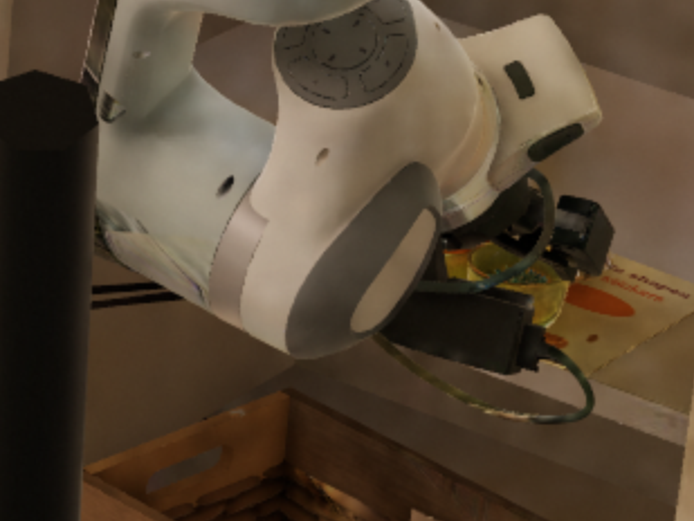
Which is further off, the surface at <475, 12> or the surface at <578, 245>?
the surface at <475, 12>
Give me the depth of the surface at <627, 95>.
266 cm
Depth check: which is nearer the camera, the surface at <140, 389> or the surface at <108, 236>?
the surface at <108, 236>
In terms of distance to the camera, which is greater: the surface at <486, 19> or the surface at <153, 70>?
the surface at <486, 19>
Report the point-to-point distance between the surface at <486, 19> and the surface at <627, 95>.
13 cm
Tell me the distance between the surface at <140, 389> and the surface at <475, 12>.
33 cm
